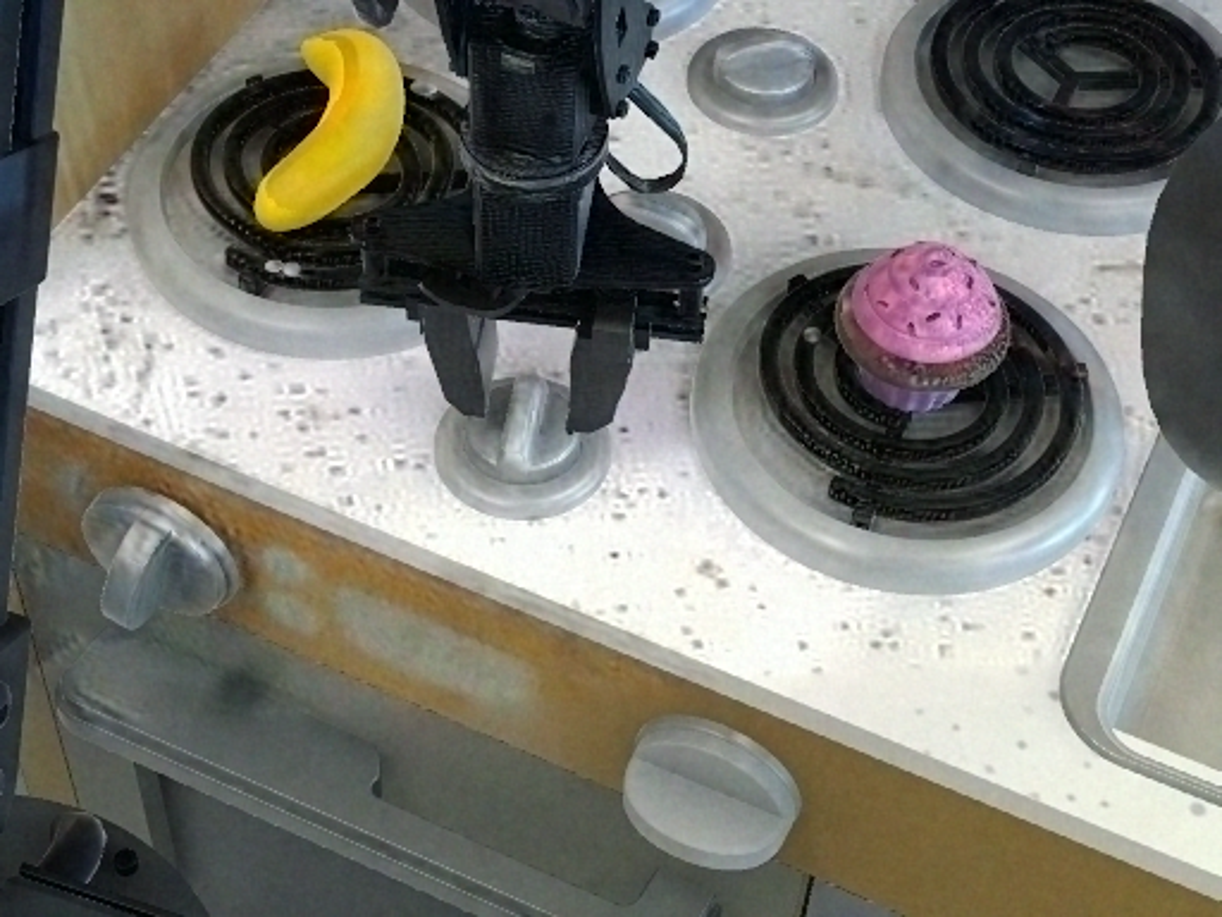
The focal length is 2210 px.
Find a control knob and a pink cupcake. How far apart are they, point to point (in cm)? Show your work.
Control knob: at (683, 789), depth ≈ 66.7 cm
Pink cupcake: at (943, 347), depth ≈ 64.0 cm
Difference across the image ≈ 15.1 cm
Depth difference = 66.7 - 64.0 = 2.7 cm
Straight-line distance = √(difference across the image² + depth difference²) = √(15.1² + 2.7²) = 15.3 cm
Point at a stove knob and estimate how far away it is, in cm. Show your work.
Position in the image: (788, 77)
Edge pixels: (714, 62), (813, 73)
Span in pixels = √((813 - 714)² + (73 - 62)²) = 100 px
Physical span ≈ 3.6 cm
Distance = focal length × physical span / span in pixels = 2210 × 3.6 / 100 = 79.6 cm
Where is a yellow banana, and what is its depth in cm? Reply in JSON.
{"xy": [363, 70], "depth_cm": 71.8}
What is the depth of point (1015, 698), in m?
0.630
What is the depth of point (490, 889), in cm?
73.0
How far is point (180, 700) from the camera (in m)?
0.770
